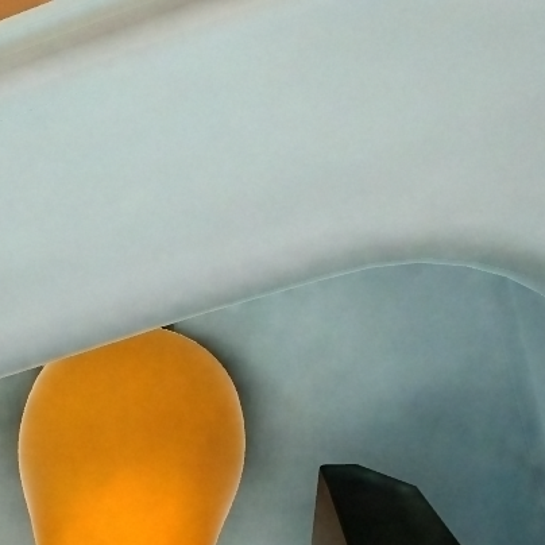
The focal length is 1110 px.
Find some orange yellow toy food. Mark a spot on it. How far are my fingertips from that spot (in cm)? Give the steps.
Where the fingertips would meet: at (119, 528), depth ≈ 14.2 cm
Orange yellow toy food: at (122, 425), depth ≈ 14.1 cm
Ahead = object depth - fingertip depth = 14.1 - 14.2 = -0.1 cm
Right of the fingertips ≈ 0.0 cm
Down from the fingertips ≈ -1.3 cm
Total distance = sqrt(ahead^2 + right^2 + down^2) = sqrt((-0.1)^2 + 0.0^2 + (-1.3)^2) = 1.3 cm
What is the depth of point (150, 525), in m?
0.133
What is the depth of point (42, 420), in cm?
14.8
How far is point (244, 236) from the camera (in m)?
0.093
